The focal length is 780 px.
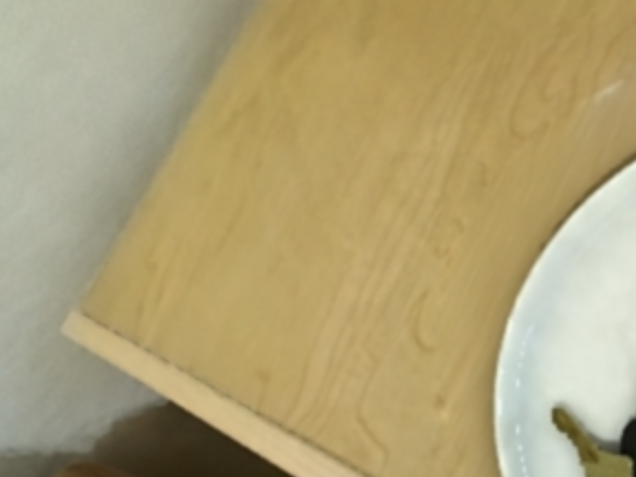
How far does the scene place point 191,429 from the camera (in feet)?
2.35

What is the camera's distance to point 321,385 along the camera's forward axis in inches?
17.05

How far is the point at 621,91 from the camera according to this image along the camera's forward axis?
0.41m

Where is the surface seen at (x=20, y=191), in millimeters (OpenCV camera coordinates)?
(-202, -32, 547)

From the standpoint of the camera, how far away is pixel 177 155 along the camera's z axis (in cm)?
59.5

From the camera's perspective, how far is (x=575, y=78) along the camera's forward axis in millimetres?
435

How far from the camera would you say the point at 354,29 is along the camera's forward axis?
553 mm

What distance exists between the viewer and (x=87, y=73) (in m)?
0.56

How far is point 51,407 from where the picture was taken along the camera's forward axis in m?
0.60

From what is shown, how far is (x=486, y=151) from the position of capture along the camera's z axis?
0.45 m

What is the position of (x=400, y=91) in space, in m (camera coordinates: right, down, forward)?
(0.054, -0.094, 0.502)
